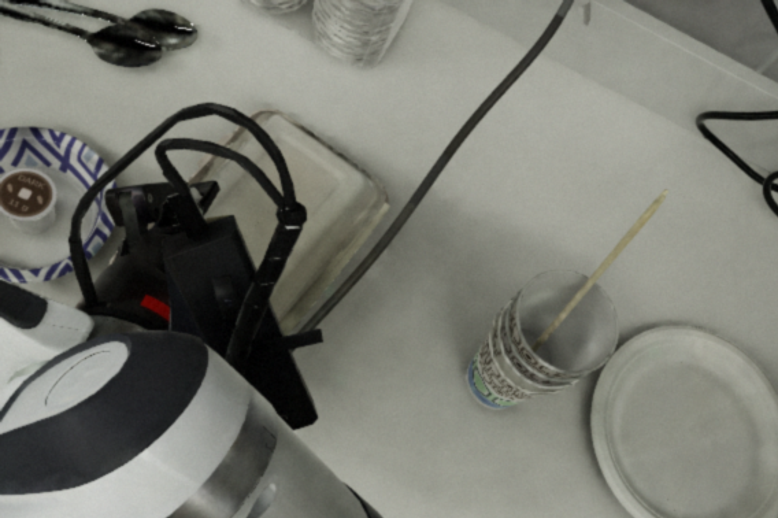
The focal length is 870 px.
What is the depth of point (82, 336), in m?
0.447
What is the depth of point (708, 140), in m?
1.012
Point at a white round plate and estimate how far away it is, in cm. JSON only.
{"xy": [677, 422], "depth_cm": 89.0}
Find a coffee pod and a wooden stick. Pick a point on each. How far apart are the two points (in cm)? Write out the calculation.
Coffee pod: at (36, 193), depth ≈ 74.5 cm
Wooden stick: at (588, 287), depth ≈ 69.8 cm
Difference in the image plane ≈ 47.0 cm
Depth difference = 74.5 - 69.8 = 4.7 cm
Distance = sqrt(difference in the image plane^2 + depth difference^2) = sqrt(47.0^2 + 4.7^2) = 47.2 cm
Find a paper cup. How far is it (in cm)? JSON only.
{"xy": [493, 393], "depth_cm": 79.3}
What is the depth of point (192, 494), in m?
0.341
